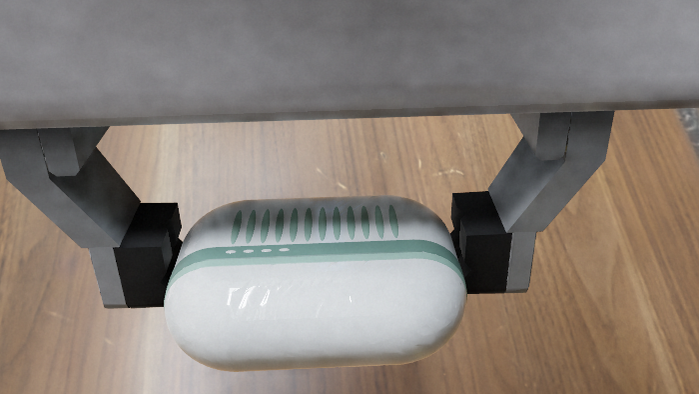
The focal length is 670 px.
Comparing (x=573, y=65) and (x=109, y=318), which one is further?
(x=109, y=318)

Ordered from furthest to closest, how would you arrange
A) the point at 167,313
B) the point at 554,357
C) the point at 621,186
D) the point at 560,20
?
the point at 621,186
the point at 554,357
the point at 167,313
the point at 560,20

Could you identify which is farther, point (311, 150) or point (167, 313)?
point (311, 150)

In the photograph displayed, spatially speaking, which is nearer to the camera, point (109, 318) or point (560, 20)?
point (560, 20)

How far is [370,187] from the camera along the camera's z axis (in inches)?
16.87

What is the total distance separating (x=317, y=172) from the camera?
43.4cm

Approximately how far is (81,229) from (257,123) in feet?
1.073

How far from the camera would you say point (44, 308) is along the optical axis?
38.8 centimetres

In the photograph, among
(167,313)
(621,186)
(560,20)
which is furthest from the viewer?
(621,186)

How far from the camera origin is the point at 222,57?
0.351 feet

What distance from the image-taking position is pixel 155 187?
0.429 meters

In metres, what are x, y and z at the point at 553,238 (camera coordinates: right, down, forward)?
(0.124, 0.025, 0.409)

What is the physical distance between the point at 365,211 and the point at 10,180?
6.9cm

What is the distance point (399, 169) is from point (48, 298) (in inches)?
8.80

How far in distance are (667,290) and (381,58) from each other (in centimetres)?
34.5

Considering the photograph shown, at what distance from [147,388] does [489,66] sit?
312mm

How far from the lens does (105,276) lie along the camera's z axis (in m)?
0.139

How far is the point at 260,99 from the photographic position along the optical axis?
111 mm

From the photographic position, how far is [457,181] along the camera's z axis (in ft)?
1.413

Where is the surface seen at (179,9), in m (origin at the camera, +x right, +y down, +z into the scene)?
(-0.026, -0.029, 0.103)

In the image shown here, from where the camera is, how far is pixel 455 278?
0.429 ft

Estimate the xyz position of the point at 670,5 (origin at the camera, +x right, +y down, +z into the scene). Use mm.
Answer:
(51, -30, 105)

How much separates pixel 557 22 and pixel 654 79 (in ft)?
0.067
